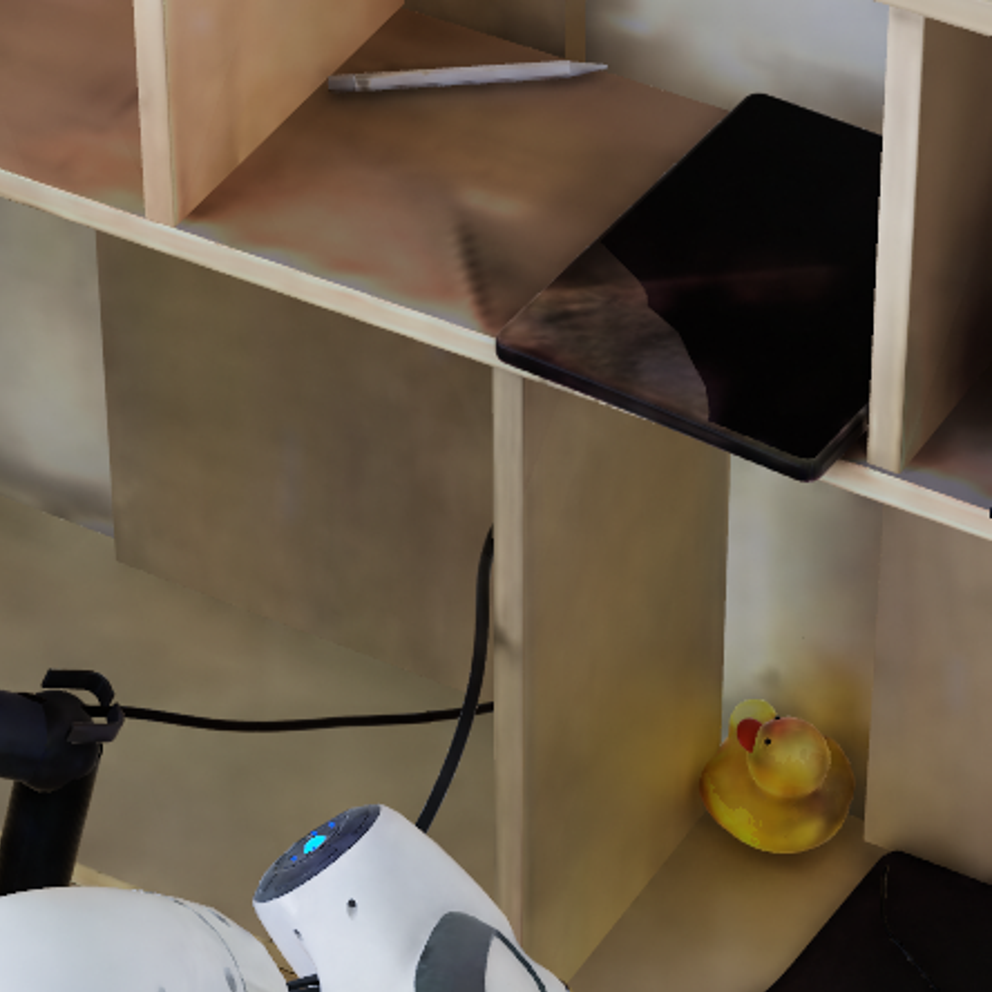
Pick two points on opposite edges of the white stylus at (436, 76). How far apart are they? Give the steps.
Actual size ≈ 14.4 cm
Opposite edges: (326, 84), (607, 66)
Size in pixels = sqrt((607 - 326)^2 + (84 - 66)^2) = 282 px
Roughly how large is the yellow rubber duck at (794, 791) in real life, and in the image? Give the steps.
Actual size ≈ 8.0 cm
Opposite edges: (717, 753), (846, 817)
Size in pixels = sqrt((846 - 717)^2 + (817 - 753)^2) = 144 px
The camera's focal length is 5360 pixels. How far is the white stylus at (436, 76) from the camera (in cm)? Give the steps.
Distance from the camera = focal length * actual size / size in pixels = 5360 * 14.4 / 282 = 273.7 cm
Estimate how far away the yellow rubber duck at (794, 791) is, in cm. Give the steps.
Distance from the camera = focal length * actual size / size in pixels = 5360 * 8.0 / 144 = 297.8 cm
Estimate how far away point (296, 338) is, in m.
2.998
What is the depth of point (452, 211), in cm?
265.9
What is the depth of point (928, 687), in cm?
288.2
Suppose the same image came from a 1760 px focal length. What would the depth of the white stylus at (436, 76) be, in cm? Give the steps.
Distance from the camera = focal length * actual size / size in pixels = 1760 * 14.4 / 282 = 89.9 cm
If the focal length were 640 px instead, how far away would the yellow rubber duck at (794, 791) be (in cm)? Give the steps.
Distance from the camera = focal length * actual size / size in pixels = 640 * 8.0 / 144 = 35.6 cm
